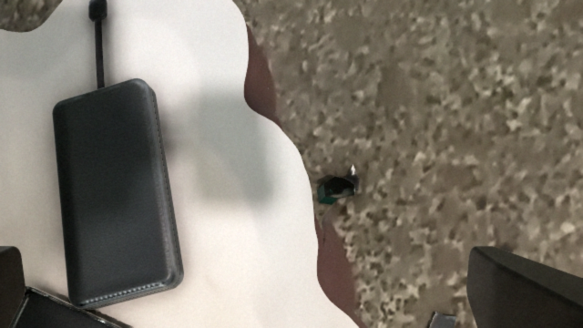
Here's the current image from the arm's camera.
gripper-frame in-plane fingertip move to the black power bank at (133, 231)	left: 0.087 meters, down: 0.081 meters
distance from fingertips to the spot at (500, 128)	0.274 meters
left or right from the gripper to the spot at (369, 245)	right
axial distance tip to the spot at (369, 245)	0.213 meters
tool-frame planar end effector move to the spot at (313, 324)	right: 0.022 meters, down: 0.127 meters
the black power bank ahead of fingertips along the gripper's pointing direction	0.221 meters
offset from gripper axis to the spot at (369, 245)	right: 0.055 meters, down: 0.086 meters
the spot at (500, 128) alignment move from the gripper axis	right: 0.136 meters, down: 0.021 meters
